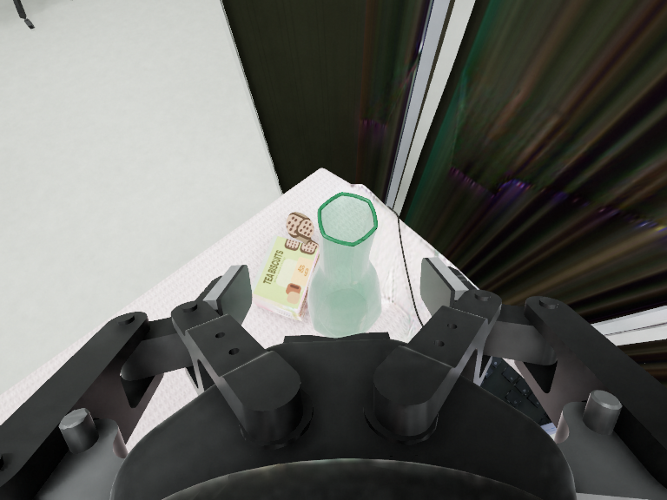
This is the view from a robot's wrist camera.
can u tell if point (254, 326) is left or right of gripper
left

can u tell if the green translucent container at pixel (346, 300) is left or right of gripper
right

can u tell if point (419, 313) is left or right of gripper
right

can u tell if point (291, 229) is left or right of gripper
left

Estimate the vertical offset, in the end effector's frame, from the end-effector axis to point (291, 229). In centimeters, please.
6.0 cm down

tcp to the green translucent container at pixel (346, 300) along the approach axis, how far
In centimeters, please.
11.2 cm

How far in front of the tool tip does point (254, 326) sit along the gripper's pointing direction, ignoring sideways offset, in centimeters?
23.4 cm

